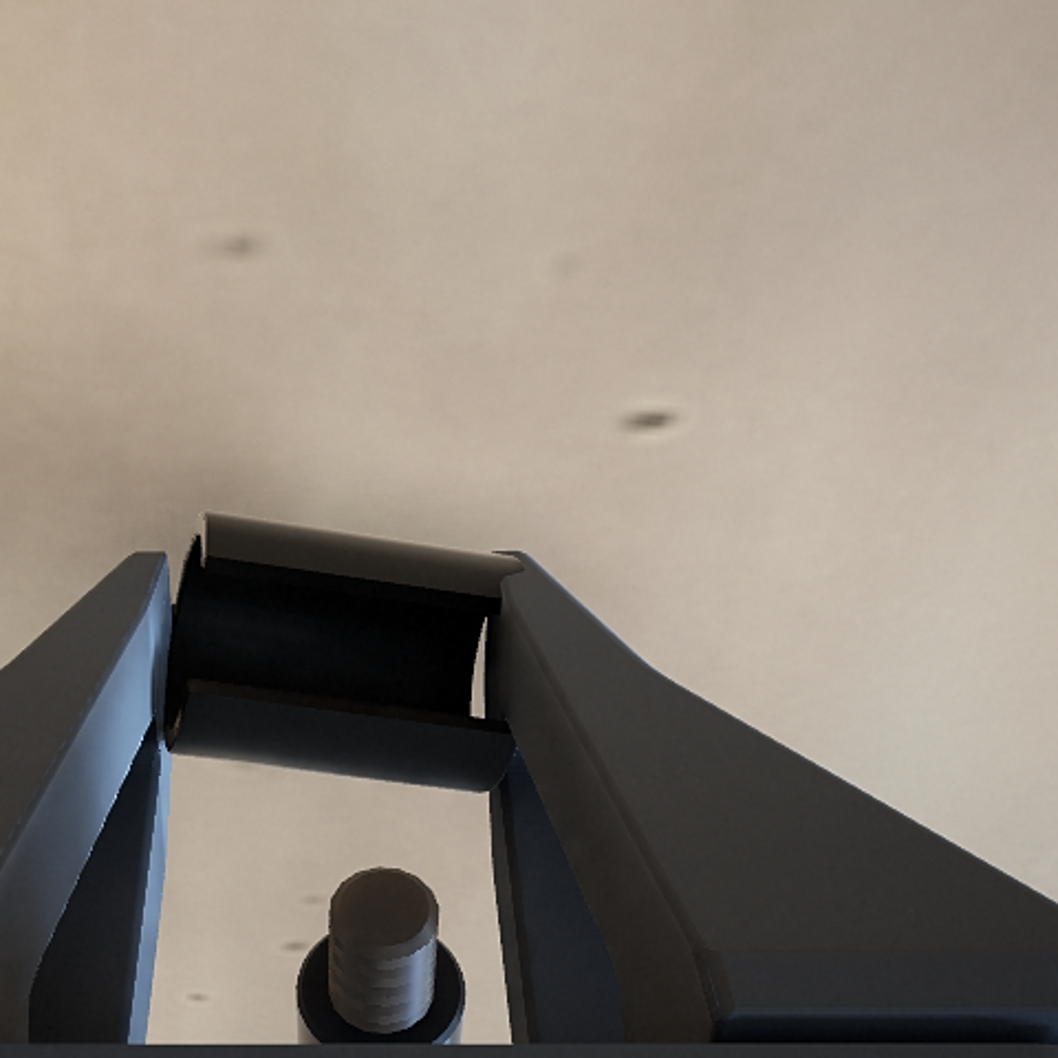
How wide is the small black cable clip where the fingers would close on it? I need it in cm. Return JSON.
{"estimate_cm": 2.5}
